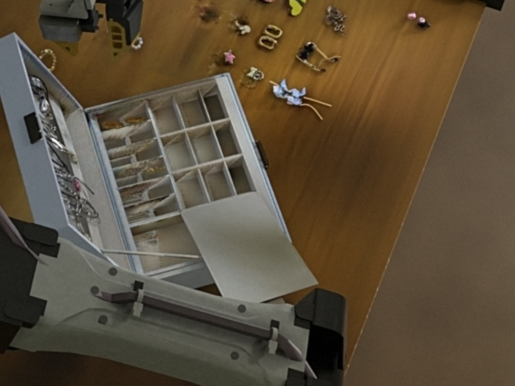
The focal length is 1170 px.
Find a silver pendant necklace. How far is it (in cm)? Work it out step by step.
Position in the image: (39, 91)
Endpoints: (35, 75), (48, 118)
Span in the image = sqrt((48 - 35)^2 + (118 - 75)^2) = 45 px
Actual span ≈ 4.7 cm
Distance from the camera = focal length * actual span / span in the image = 1170 * 4.7 / 45 = 122.2 cm
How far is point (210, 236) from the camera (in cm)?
123.6
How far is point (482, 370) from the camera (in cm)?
201.3
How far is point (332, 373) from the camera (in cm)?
80.5
